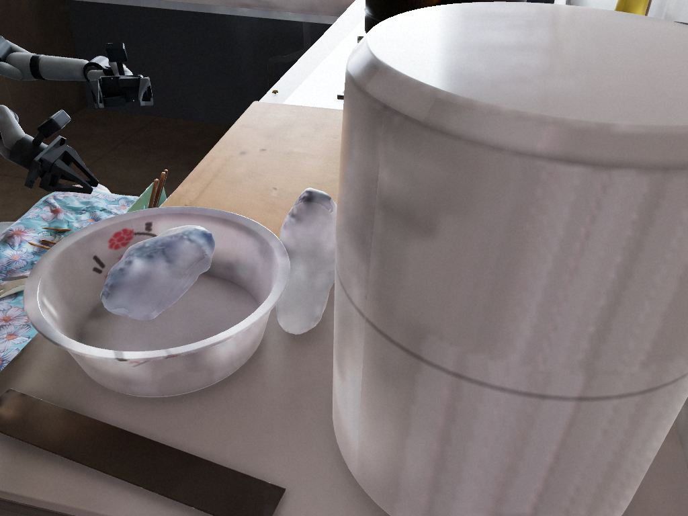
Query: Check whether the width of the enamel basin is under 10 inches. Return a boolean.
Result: true
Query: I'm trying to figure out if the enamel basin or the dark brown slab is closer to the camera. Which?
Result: the dark brown slab
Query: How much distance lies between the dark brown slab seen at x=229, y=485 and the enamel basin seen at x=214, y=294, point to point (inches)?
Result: 9.0 inches
